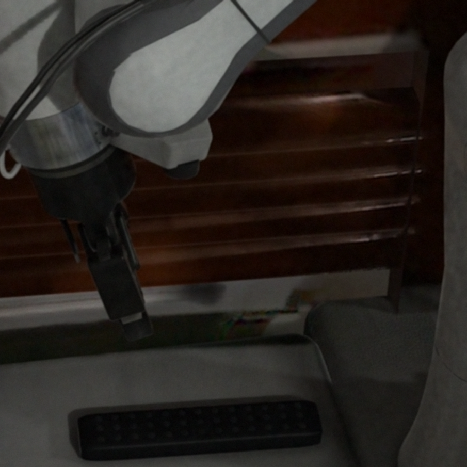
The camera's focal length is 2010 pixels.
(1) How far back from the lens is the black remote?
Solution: 1.68m
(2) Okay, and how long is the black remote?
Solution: 0.20m
